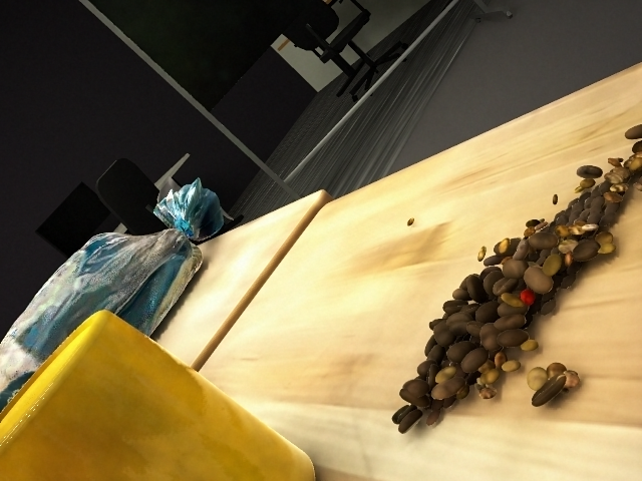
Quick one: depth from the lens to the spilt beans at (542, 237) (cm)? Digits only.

24.1

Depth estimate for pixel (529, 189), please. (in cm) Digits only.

31.5

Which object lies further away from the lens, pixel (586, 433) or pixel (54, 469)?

pixel (54, 469)

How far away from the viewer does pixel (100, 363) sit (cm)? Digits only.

24.2

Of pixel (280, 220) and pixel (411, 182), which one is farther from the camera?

pixel (280, 220)

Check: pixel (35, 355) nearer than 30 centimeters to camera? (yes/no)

No.

